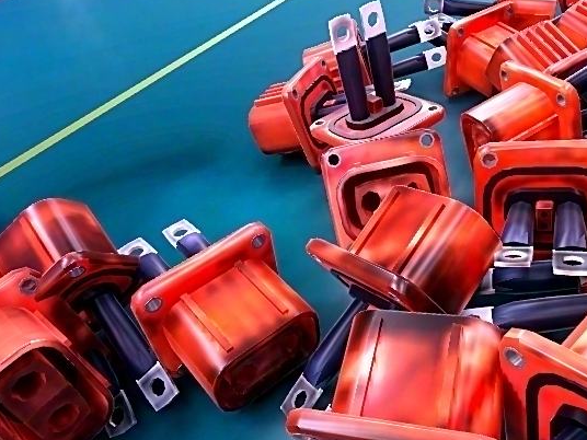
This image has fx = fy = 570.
Does point column 42, row 136 or point column 473, row 90 sit farther from the camera?
point column 42, row 136
depth from camera for point column 509, row 213
Report lengths in centimetres. Digits only.
14.9
Work out how far point column 350, row 349 is from the camera's viewpoint. Report lengths in centimetres. Digits only.
11.3
Which one is more in the foreground, point column 467, row 218 or point column 302, row 292?
point column 467, row 218
